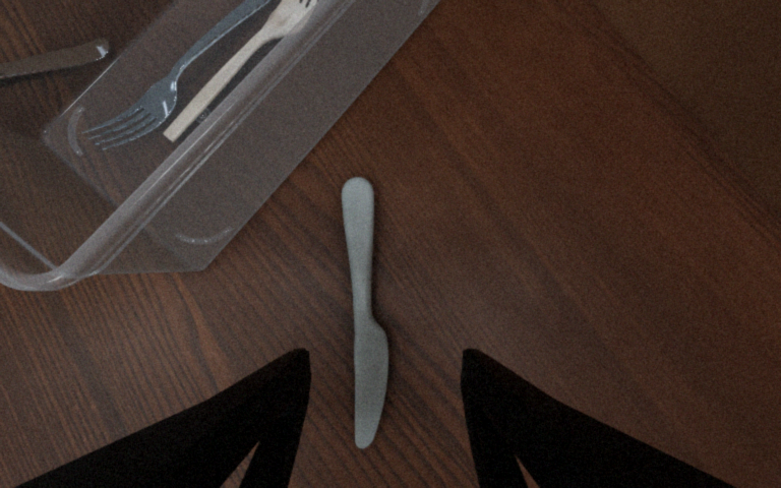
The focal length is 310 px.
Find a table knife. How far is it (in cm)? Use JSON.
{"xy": [367, 415], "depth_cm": 19.0}
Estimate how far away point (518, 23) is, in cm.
23.8
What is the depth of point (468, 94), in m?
0.229
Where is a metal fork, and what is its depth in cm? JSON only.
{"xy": [166, 101], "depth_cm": 21.8}
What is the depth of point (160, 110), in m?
0.219
